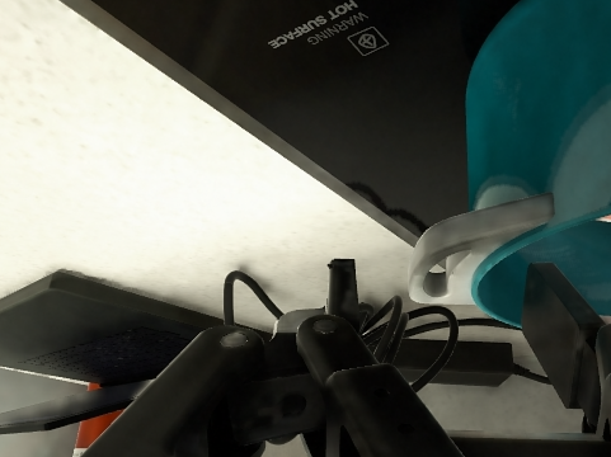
Input: How far does the camera sit from the black laptop at (3, 333)? Measure in centimeters. Roughly is fine.
Output: 57cm
Input: How far does the camera sit from the surface at (564, 321)? Measure in centimeters. Roughly is fine.
Output: 14cm
Input: How far does the camera sit from the surface at (245, 84)? Measure in centimeters. Roughly is fine.
Output: 22cm
Input: How far does the camera sit from the surface at (459, 245)? Measure in centimeters. Roughly is fine.
Output: 14cm
Input: How far does the camera sit from the surface at (258, 225)? Measure in centimeters. Roughly is fine.
Output: 35cm
Input: How far does the camera sit from the surface at (117, 133)? Measure in centimeters. Roughly is fine.
Output: 27cm
